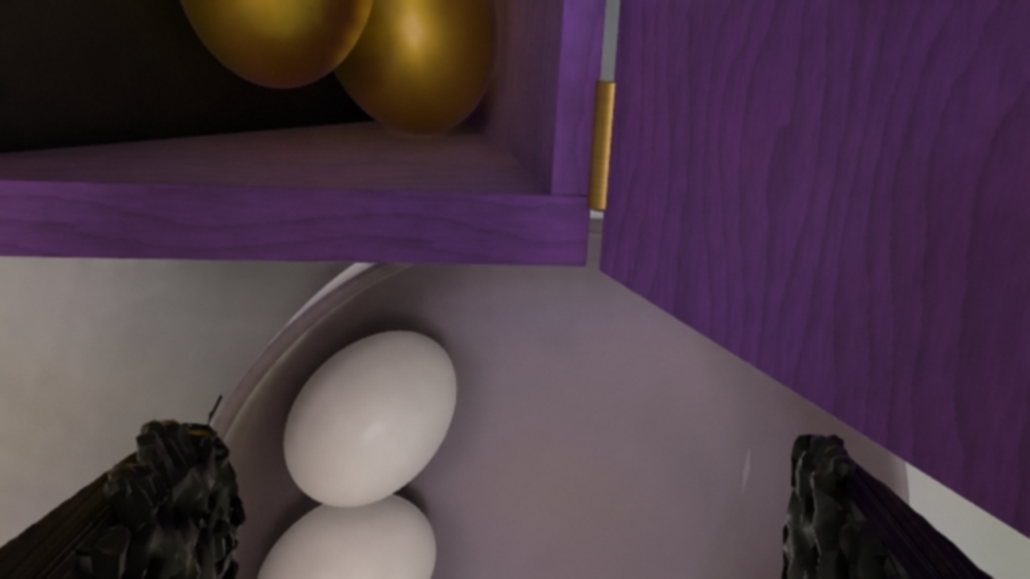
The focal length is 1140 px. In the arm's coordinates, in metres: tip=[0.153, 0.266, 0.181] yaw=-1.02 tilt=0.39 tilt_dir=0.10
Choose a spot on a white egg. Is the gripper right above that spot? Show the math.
White egg: pixel (352, 405)
Spot straight below the gripper: (409, 215)
Gap right in the picture ≈ -0.009 m
Gap up in the picture ≈ -0.076 m
Picture right, in the arm's axes = (cos(yaw), sin(yaw)) = (cos(-1.02), sin(-1.02)) = (0.523, -0.852)
Picture up, in the arm's axes = (-sin(yaw), cos(yaw)) = (0.852, 0.523)
Move = gap right * picture right + gap up * picture up = -0.009 * (0.523, -0.852) + (-0.076) * (0.852, 0.523) = (-0.069, -0.032) m
New position = tip + move = (0.153, 0.266) + (-0.069, -0.032) = (0.084, 0.234) m
Length of the move = sqrt((-0.069)^2 + (-0.032)^2) = 0.076 m
Lined up (within 0.02 m)? 0.076 >= 0.02, so no
